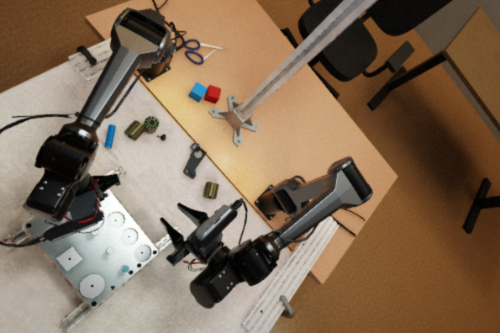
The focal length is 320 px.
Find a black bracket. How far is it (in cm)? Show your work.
Pixel: (194, 164)
Endpoints: (187, 176), (201, 148)
Span in pixels = √((201 − 187)² + (176 − 148)²) = 31 px
Physical span ≈ 9.6 cm
Distance from the camera = focal length × physical span ÷ span in pixels = 320 × 9.6 ÷ 31 = 99.1 cm
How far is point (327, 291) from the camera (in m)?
1.92
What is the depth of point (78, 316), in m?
0.73
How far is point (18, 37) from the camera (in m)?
1.53
